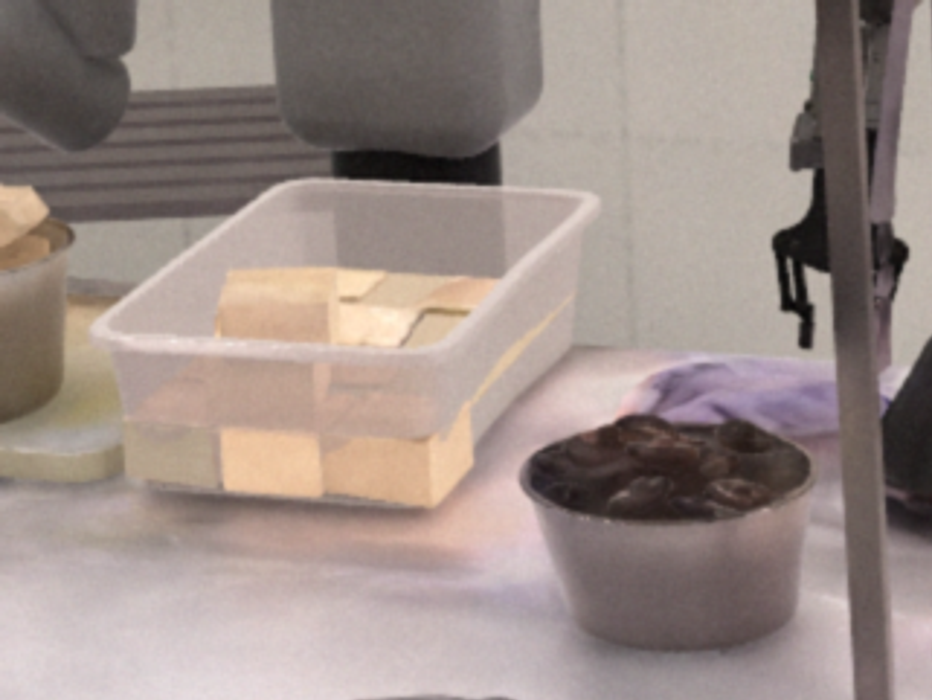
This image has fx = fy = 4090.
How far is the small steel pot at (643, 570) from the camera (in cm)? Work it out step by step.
Real size ≈ 15.2 cm
Edge pixels: (546, 545), (806, 548)
Apparent size = √((806 - 546)² + (548 - 545)²) = 260 px
Depth = focal length × real size / apparent size = 4090 × 15.2 / 260 = 239.1 cm
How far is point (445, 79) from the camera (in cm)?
299.8
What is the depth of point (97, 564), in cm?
253.1
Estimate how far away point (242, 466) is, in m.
2.62
